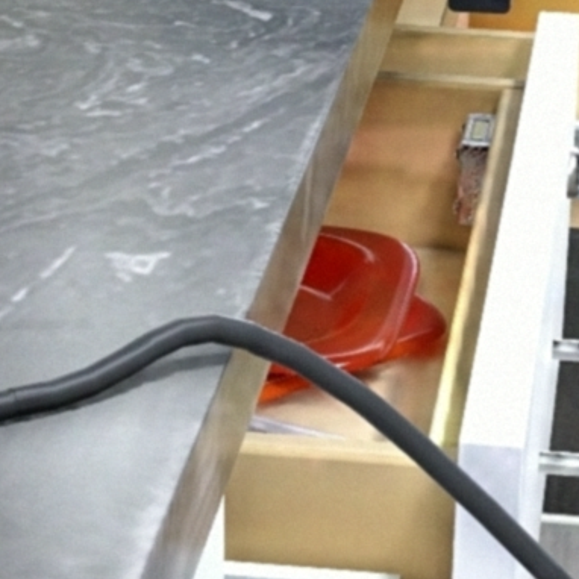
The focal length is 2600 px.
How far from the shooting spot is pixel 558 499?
97.64 inches

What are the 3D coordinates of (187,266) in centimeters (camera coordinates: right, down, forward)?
(-2.9, -0.7, 74.1)

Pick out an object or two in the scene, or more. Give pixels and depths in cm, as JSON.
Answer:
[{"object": "cable", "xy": [252, 335], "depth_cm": 67.7}]

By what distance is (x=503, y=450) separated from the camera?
75.4 centimetres

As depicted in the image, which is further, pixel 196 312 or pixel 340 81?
pixel 340 81

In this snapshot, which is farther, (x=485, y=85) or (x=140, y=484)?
(x=485, y=85)

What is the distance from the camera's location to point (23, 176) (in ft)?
2.641

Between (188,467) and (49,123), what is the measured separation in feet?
0.817

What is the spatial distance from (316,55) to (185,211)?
16.1 centimetres

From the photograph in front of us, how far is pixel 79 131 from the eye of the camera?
2.772 ft

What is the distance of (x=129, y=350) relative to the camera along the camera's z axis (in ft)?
2.160

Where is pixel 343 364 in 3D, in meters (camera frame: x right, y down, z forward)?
(0.021, 0.029, 1.000)

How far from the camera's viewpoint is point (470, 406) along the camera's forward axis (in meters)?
0.776

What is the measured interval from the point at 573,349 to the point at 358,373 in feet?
0.283

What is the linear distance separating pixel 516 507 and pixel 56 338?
15.4cm

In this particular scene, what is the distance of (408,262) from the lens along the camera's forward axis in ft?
3.582

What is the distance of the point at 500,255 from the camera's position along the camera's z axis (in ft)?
2.915

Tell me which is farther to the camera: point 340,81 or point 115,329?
point 340,81
